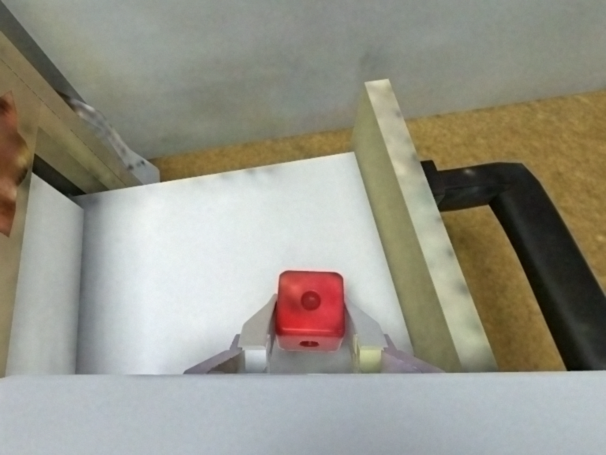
* **camera depth of the point at (510, 386):** 9.1 cm.
* **the red block @ (315, 310) depth from viewpoint:** 17.4 cm.
* **depth of the point at (258, 285):** 23.5 cm.
* **distance camera to the point at (129, 393):** 8.9 cm.
* **front-most of the point at (32, 193), the point at (427, 149):** The point at (32, 193).
* **the point at (32, 193)–the red block @ (315, 310) distance:** 18.2 cm.
